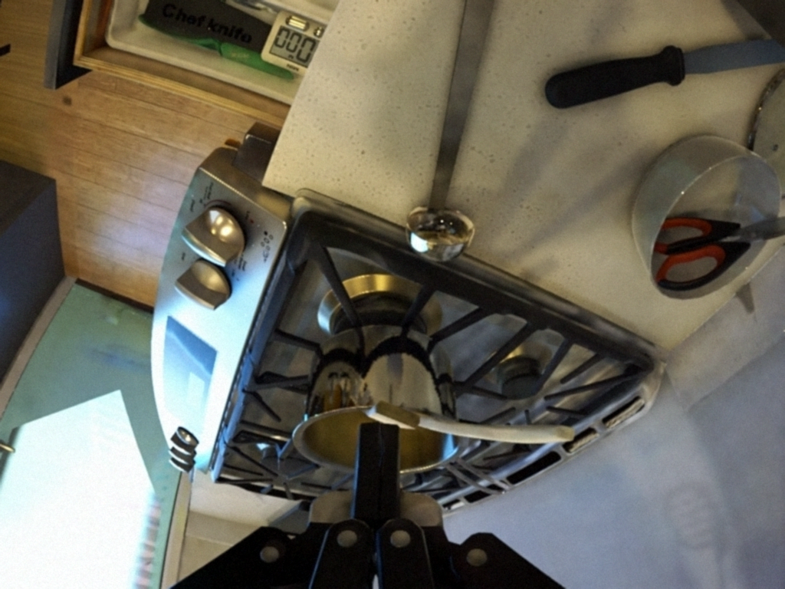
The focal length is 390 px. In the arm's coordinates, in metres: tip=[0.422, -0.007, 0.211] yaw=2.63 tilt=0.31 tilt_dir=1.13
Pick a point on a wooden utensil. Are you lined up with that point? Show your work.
Wooden utensil: at (384, 412)
Where the gripper would land: (379, 140)
Offset right in the image ≈ 0.002 m
Offset up in the image ≈ -0.052 m
Image right, in the arm's axes = (cos(yaw), sin(yaw)) = (cos(2.63), sin(2.63)) = (-0.872, 0.490)
Image up, in the arm's axes = (-sin(yaw), cos(yaw)) = (-0.490, -0.872)
Move = offset right × image right + offset up × image up = 0.002 × (-0.872, 0.490) + (-0.052) × (-0.490, -0.872) = (0.024, 0.046) m
New position = tip + move = (0.422, -0.007) + (0.024, 0.046) = (0.446, 0.039) m
Distance to move = √(0.024² + 0.046²) = 0.052 m
Lined up (within 0.02 m)? 0.052 ≥ 0.02, so no
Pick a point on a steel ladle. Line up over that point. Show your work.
Steel ladle: at (453, 235)
Where the gripper would land: (379, 140)
Offset right in the image ≈ 0.065 m
Offset up in the image ≈ -0.084 m
Image right, in the arm's axes = (cos(yaw), sin(yaw)) = (cos(2.63), sin(2.63)) = (-0.872, 0.490)
Image up, in the arm's axes = (-sin(yaw), cos(yaw)) = (-0.490, -0.872)
Move = offset right × image right + offset up × image up = 0.065 × (-0.872, 0.490) + (-0.084) × (-0.490, -0.872) = (-0.016, 0.105) m
New position = tip + move = (0.422, -0.007) + (-0.016, 0.105) = (0.406, 0.098) m
Distance to move = √((-0.016)² + 0.105²) = 0.106 m
Lined up to begin with (within 0.02 m)? 0.106 ≥ 0.02, so no
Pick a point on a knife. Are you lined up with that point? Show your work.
Knife: at (603, 74)
Where the gripper would land: (379, 140)
Offset right in the image ≈ 0.170 m
Offset up in the image ≈ 0.075 m
Image right, in the arm's axes = (cos(yaw), sin(yaw)) = (cos(2.63), sin(2.63)) = (-0.872, 0.490)
Image up, in the arm's axes = (-sin(yaw), cos(yaw)) = (-0.490, -0.872)
Move = offset right × image right + offset up × image up = 0.170 × (-0.872, 0.490) + 0.075 × (-0.490, -0.872) = (-0.185, 0.018) m
New position = tip + move = (0.422, -0.007) + (-0.185, 0.018) = (0.237, 0.011) m
Distance to move = √((-0.185)² + 0.018²) = 0.186 m
Lined up (within 0.02 m)? 0.186 ≥ 0.02, so no
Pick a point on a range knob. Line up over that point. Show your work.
Range knob: at (204, 290)
Where the gripper would land: (379, 140)
Offset right in the image ≈ -0.177 m
Offset up in the image ≈ -0.128 m
Image right, in the arm's axes = (cos(yaw), sin(yaw)) = (cos(2.63), sin(2.63)) = (-0.872, 0.490)
Image up, in the arm's axes = (-sin(yaw), cos(yaw)) = (-0.490, -0.872)
Move = offset right × image right + offset up × image up = -0.177 × (-0.872, 0.490) + (-0.128) × (-0.490, -0.872) = (0.217, 0.025) m
New position = tip + move = (0.422, -0.007) + (0.217, 0.025) = (0.639, 0.018) m
Distance to move = √(0.217² + 0.025²) = 0.218 m
Lined up to begin with (within 0.02 m)? 0.218 ≥ 0.02, so no
